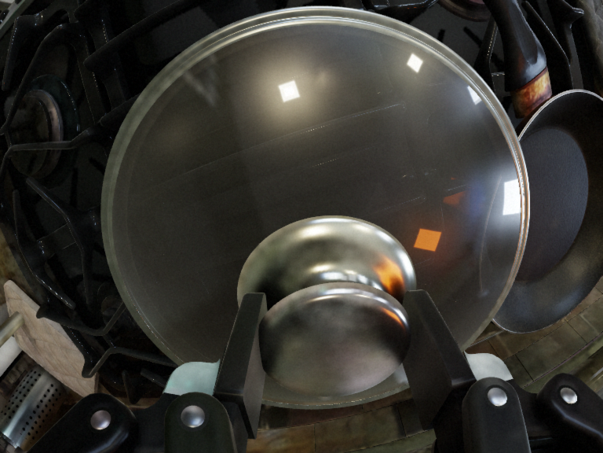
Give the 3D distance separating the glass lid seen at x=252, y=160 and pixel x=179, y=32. ~19.5 centimetres
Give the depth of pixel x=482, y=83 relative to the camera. ~7.9 centimetres
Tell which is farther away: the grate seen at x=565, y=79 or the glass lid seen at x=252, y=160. the grate
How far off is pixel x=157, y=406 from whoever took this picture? ~4.5 centimetres
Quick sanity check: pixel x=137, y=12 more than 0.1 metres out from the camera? yes
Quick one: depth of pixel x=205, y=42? ~7.6 centimetres
